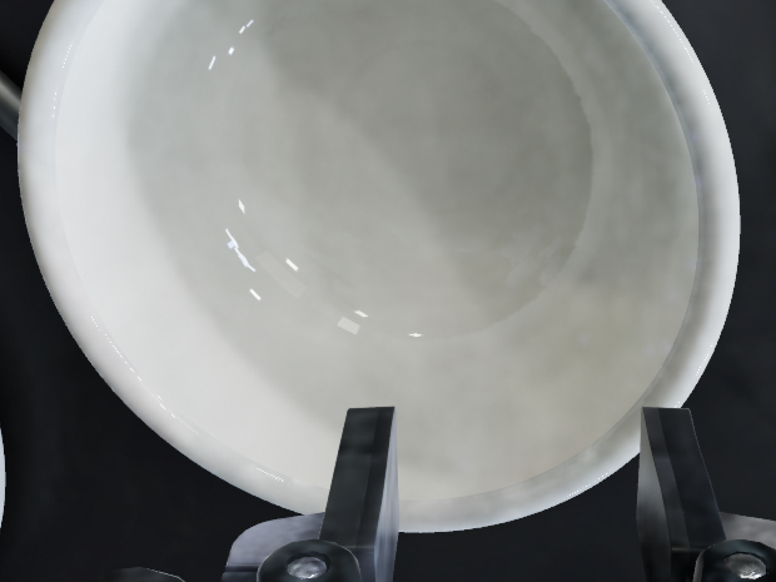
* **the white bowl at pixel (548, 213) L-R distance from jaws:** 1 cm to the right
